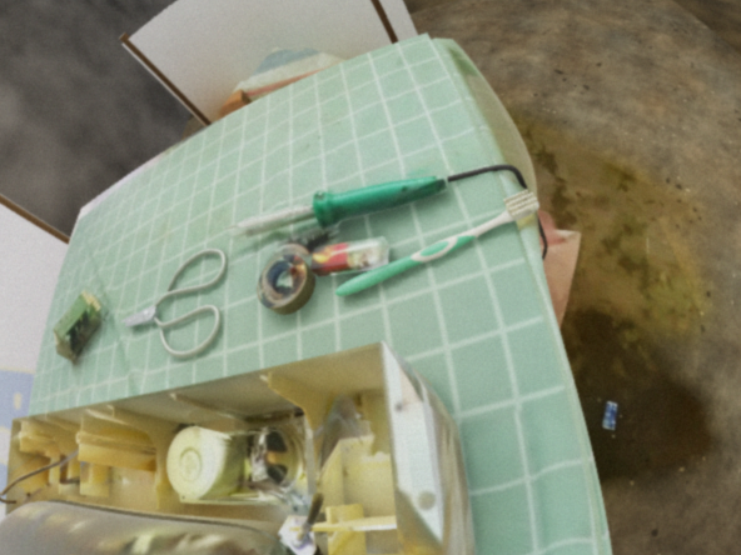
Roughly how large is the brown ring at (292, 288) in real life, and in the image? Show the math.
Real size ≈ 5.6 cm
Edge pixels: (264, 306), (307, 263)
Size in the image = √((307 - 264)² + (306 - 263)²) = 61 px
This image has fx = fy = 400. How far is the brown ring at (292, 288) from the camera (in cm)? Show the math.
Depth = focal length × real size / size in the image = 400 × 5.6 / 61 = 36.7 cm
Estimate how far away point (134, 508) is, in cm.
36.0
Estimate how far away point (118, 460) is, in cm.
31.4
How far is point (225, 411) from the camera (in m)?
0.313
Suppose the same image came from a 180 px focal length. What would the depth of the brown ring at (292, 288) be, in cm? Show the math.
Depth = focal length × real size / size in the image = 180 × 5.6 / 61 = 16.5 cm
